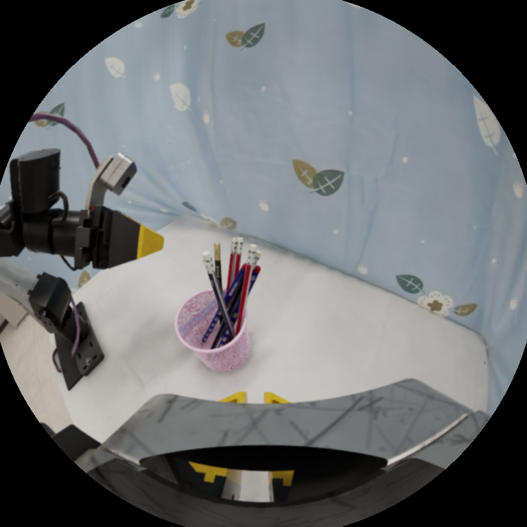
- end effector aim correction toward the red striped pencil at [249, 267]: Left by 1 centimetre / up by 5 centimetres
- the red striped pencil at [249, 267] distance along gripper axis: 11 centimetres
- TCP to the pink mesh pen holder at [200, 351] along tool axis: 7 centimetres
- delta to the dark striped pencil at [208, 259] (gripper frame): Left by 4 centimetres / up by 6 centimetres / forward by 8 centimetres
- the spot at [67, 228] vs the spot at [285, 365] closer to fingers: The spot at [285, 365]
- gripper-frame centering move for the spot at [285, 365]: Right by 4 centimetres / down by 11 centimetres
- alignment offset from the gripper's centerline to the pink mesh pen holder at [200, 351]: Left by 6 centimetres / down by 3 centimetres
